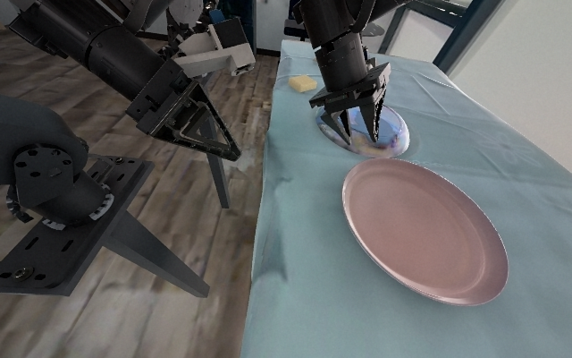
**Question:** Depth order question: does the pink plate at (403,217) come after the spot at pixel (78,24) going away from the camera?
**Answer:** Yes.

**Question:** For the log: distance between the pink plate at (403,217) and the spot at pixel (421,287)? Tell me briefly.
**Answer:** About 11.2 centimeters, straight-line.

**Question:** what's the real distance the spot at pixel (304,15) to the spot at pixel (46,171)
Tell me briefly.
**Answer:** 32.1 centimeters

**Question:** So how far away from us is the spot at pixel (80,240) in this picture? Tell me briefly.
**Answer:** The camera is 23.3 centimeters from the spot at pixel (80,240).

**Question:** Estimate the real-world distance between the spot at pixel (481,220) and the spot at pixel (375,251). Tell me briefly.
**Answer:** 20.1 centimeters

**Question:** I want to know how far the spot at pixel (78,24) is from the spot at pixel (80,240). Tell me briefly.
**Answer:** Roughly 23.7 centimeters in a straight line.

